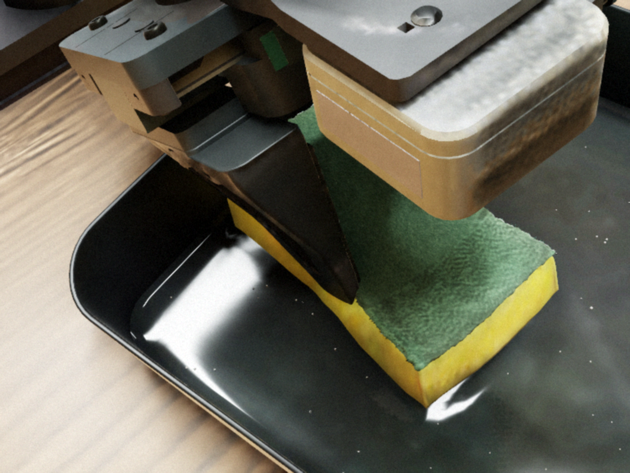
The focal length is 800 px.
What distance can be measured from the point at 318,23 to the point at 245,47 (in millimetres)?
45

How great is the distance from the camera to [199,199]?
0.266m

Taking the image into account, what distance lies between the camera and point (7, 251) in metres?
0.291

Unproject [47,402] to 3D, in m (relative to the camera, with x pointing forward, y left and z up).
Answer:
(0.255, 0.086, -0.053)

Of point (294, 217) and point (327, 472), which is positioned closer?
point (294, 217)

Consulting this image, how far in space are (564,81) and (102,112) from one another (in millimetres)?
232

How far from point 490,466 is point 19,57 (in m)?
0.234

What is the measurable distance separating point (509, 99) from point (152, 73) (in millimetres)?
76

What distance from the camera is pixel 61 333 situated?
26.9 centimetres

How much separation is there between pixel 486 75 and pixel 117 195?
197mm

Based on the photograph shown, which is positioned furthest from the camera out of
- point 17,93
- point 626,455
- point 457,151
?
point 17,93

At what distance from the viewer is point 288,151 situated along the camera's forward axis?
18.3cm

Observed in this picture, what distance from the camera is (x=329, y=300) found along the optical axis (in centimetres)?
25.0

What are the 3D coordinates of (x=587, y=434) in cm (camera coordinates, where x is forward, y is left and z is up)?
(22.2, -7.6, -5.5)

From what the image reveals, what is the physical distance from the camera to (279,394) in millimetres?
239

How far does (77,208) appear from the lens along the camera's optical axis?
0.979 ft

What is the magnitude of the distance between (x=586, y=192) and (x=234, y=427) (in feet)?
0.477

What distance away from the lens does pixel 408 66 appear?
0.413 feet

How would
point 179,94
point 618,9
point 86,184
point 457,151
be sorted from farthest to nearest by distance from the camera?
point 86,184 → point 618,9 → point 179,94 → point 457,151

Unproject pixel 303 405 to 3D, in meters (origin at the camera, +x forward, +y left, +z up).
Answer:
(0.236, 0.003, -0.050)

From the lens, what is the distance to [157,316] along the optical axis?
25.9cm

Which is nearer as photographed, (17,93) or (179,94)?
(179,94)

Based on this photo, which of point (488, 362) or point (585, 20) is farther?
point (488, 362)
